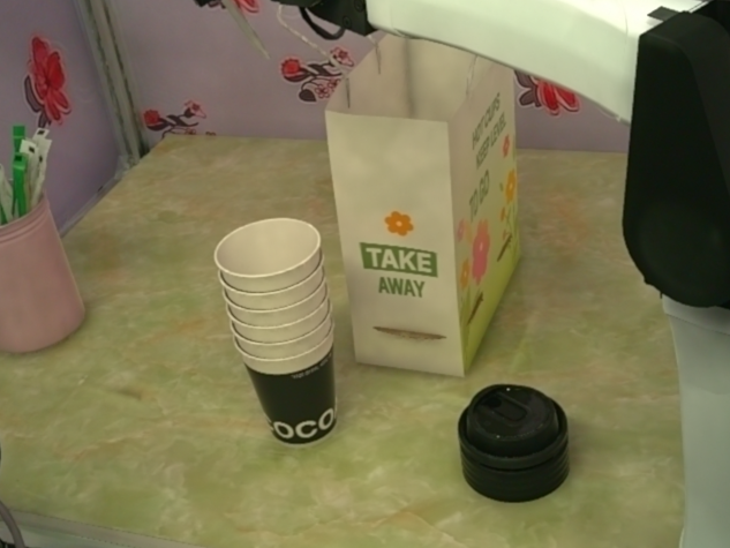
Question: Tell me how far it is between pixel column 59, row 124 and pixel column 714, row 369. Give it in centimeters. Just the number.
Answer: 112.9

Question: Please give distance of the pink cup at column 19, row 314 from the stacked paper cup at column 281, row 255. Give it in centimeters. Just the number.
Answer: 34.5

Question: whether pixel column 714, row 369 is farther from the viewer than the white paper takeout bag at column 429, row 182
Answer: No.

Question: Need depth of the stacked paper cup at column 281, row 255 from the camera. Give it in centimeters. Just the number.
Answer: 97.6

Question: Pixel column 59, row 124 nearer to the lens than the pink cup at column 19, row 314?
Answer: No.

